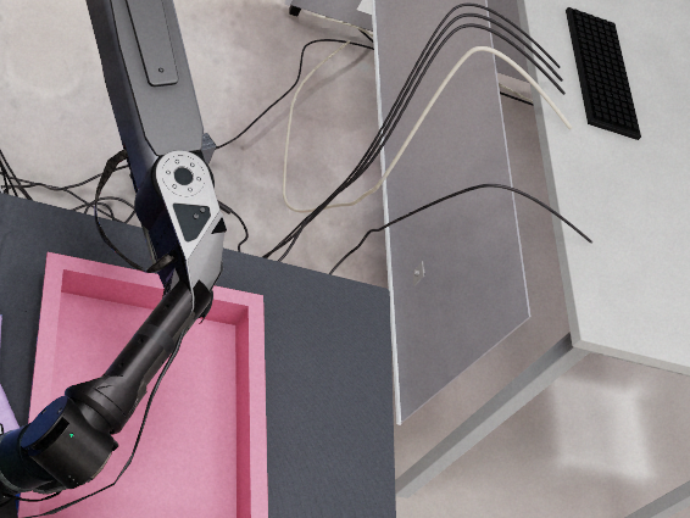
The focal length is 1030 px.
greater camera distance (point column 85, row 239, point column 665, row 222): point column 665, row 222
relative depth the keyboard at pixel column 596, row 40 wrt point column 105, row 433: 1.5 meters
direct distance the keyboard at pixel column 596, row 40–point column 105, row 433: 1.8 meters
